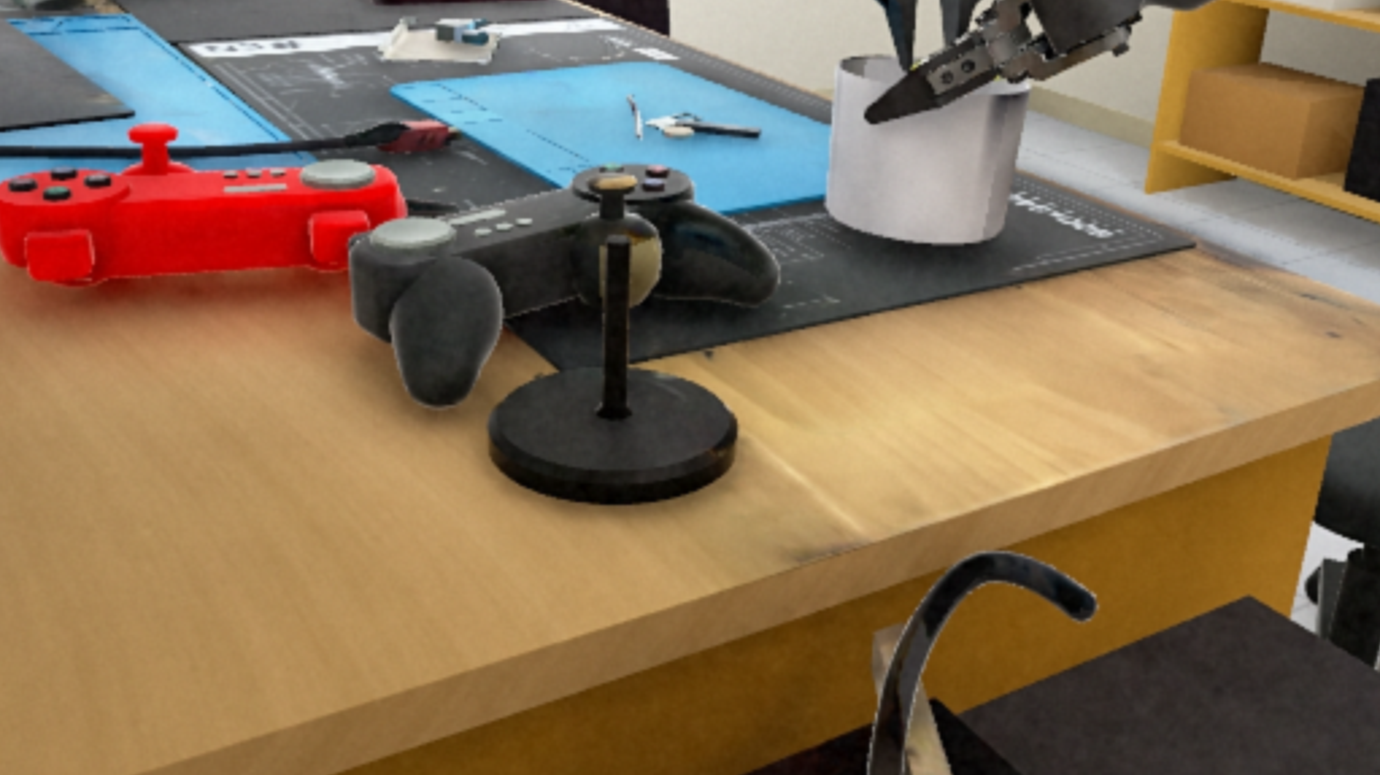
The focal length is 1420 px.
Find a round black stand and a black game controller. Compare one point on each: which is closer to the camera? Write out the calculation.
Round black stand: at (681, 452), depth ~ 43.7 cm
Black game controller: at (425, 290), depth ~ 48.1 cm
Compare the depths: 43.7 < 48.1
Closer to the camera: round black stand
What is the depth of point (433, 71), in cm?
93.6
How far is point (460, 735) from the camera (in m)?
0.375
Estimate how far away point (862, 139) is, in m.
0.623
